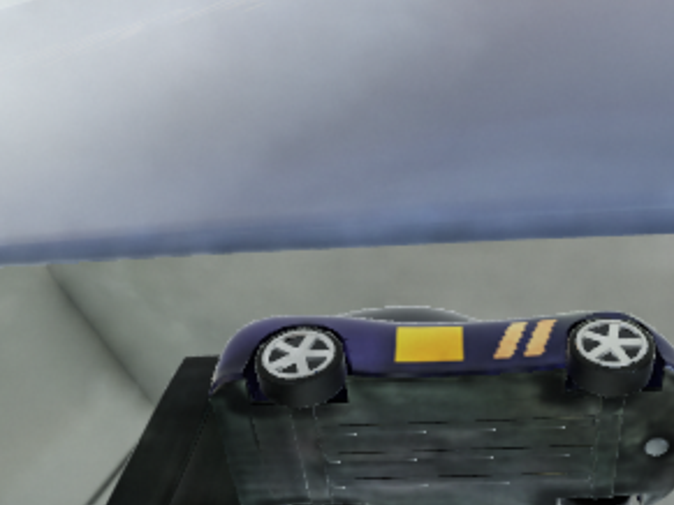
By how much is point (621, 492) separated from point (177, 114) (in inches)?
3.15

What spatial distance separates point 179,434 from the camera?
99 millimetres

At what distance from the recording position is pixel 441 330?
0.10 meters

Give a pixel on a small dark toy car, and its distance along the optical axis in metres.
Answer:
[302,438], 0.105 metres

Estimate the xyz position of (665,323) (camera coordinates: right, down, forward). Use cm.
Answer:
(8.1, 1.8, 17.7)

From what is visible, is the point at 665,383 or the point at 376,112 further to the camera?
the point at 665,383

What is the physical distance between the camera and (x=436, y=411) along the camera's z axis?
0.327ft

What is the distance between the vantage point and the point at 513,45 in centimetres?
5.9

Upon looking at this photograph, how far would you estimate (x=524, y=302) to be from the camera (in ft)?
0.63

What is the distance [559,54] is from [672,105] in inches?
0.54

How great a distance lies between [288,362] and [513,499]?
0.04 meters

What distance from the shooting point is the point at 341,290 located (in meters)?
0.22

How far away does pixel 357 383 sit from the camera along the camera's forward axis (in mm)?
98

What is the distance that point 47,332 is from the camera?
0.27 meters

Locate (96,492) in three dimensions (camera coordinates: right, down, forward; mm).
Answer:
(-81, 83, 282)

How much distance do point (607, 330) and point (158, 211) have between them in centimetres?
6.6
